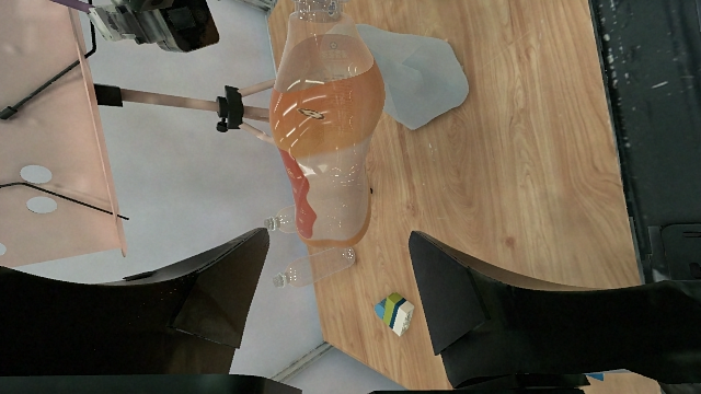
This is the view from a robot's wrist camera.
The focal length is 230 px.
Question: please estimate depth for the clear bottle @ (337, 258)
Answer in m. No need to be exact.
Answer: 0.56 m.

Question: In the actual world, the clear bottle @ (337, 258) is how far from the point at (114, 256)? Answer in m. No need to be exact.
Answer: 0.49 m.

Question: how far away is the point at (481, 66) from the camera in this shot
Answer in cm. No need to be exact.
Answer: 34 cm.

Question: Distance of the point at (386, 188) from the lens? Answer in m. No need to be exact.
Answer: 0.50 m.

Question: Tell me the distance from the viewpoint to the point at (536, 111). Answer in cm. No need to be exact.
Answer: 30 cm.

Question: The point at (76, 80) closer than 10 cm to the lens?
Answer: No.

